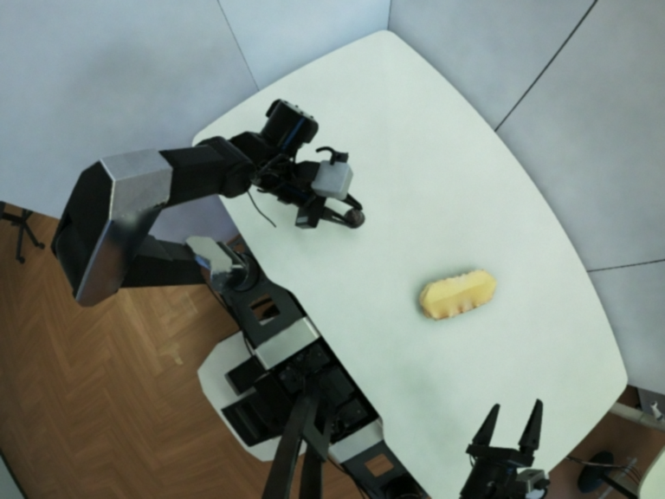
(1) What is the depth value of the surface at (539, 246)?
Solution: About 541 millimeters.
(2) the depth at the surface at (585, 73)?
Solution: Roughly 281 millimeters from the viewpoint.
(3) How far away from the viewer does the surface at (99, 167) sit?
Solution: Maybe 192 millimeters.
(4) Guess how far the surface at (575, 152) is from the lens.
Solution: It's about 399 millimeters away.
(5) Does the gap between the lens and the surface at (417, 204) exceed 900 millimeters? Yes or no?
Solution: No.
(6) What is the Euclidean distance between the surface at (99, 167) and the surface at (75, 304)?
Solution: Roughly 1916 millimeters in a straight line.
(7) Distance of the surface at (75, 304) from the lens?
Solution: It's roughly 1383 millimeters from the lens.
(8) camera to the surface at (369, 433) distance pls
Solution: Depth: 586 millimeters.
